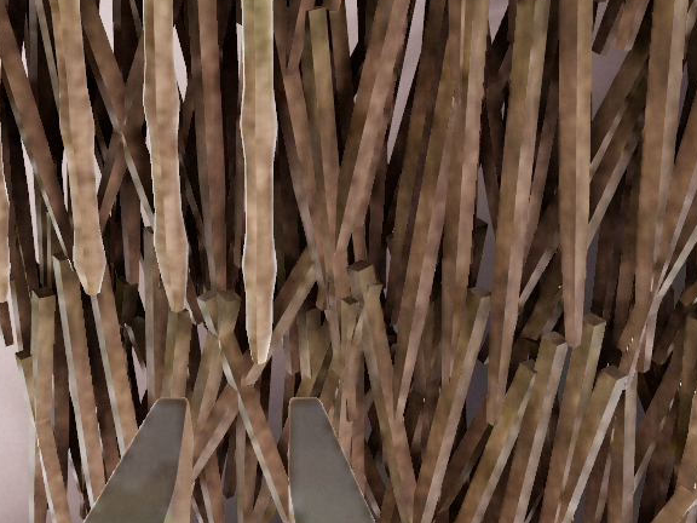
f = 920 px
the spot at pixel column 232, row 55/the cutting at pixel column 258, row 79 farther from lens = The spot at pixel column 232, row 55.
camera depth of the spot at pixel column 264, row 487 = 8.4 inches.
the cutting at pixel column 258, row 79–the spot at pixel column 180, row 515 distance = 2.9 inches.
